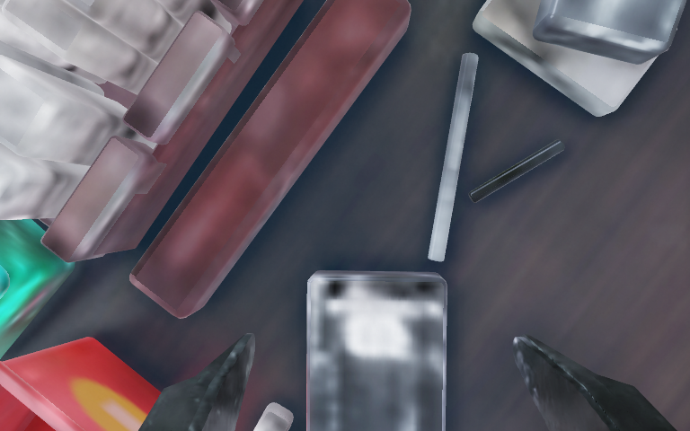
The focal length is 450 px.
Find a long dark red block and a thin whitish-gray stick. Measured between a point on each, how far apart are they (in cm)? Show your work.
Long dark red block: pixel (227, 202), depth ≈ 16.7 cm
Thin whitish-gray stick: pixel (451, 180), depth ≈ 17.9 cm
Difference across the image ≈ 8.7 cm
Depth difference = 17.9 - 16.7 = 1.2 cm
Total distance = √(difference across the image² + depth difference²) = √(8.7² + 1.2²) = 8.8 cm
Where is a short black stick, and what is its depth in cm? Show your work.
Location: (494, 183)
Edges: (469, 199), (563, 143)
Apparent size = √((563 - 469)² + (199 - 143)²) = 109 px
Physical size ≈ 4.3 cm
Distance = focal length × physical size / apparent size = 450 × 4.3 / 109 = 17.8 cm
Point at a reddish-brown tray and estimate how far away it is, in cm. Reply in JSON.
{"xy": [141, 174], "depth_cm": 15.7}
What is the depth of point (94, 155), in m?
0.15
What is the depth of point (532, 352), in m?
0.12
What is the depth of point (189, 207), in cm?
16.8
